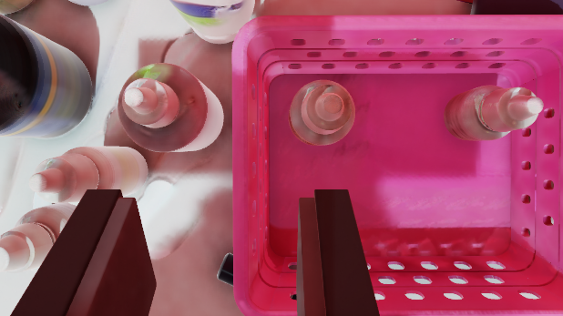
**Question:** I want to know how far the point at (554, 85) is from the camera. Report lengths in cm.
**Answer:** approx. 20.6cm

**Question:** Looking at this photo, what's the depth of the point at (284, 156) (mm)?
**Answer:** approx. 237mm

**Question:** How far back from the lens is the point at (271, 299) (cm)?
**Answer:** approx. 19.2cm

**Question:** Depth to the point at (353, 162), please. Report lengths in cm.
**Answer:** approx. 23.7cm

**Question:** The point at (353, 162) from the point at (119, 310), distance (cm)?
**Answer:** approx. 17.4cm

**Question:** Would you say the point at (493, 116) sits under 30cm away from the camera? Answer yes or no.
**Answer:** yes

